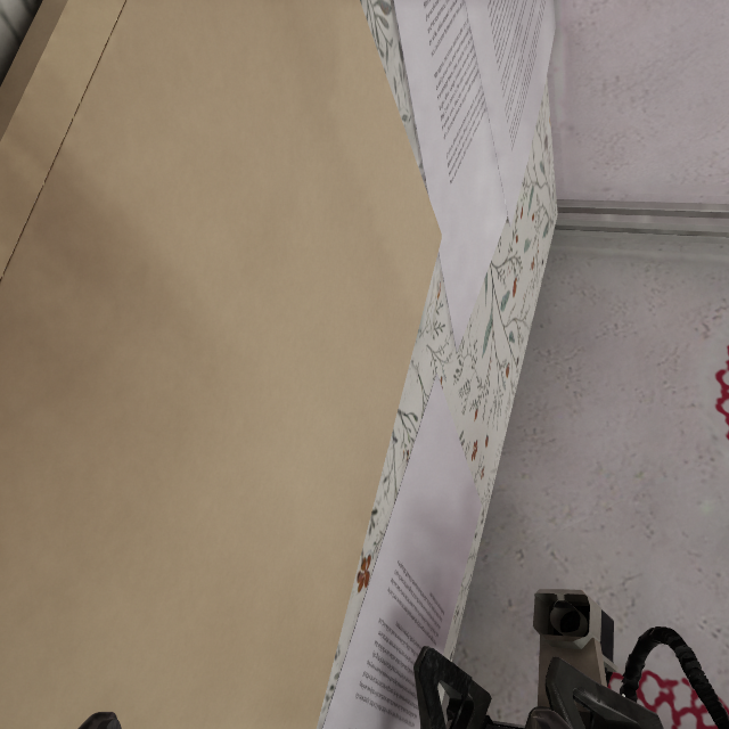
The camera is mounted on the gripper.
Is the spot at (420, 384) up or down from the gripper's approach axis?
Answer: It's down in the gripper's frame.
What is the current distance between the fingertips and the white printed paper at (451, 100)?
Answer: My estimate: 32.2 cm.
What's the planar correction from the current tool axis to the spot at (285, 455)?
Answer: Move 1.5 cm left and 2.5 cm down.
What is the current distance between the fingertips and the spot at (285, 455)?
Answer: My estimate: 12.7 cm.
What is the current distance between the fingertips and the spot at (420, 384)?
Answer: My estimate: 28.3 cm.
